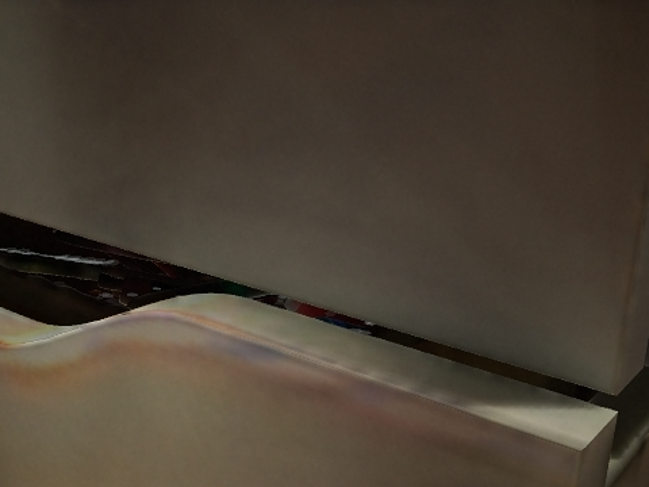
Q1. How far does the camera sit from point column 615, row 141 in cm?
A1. 11.9

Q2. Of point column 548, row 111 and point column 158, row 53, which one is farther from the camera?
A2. point column 158, row 53

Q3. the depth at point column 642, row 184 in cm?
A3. 11.8

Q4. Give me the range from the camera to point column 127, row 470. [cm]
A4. 16.8

